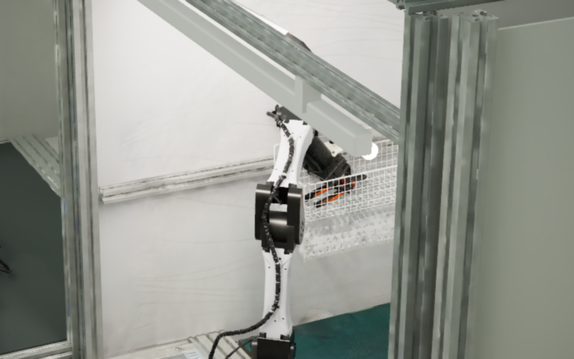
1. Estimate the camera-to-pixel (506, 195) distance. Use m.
1.97
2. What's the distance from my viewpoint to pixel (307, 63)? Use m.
2.20
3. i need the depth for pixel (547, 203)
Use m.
2.01
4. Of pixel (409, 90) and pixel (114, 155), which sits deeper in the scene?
pixel (114, 155)
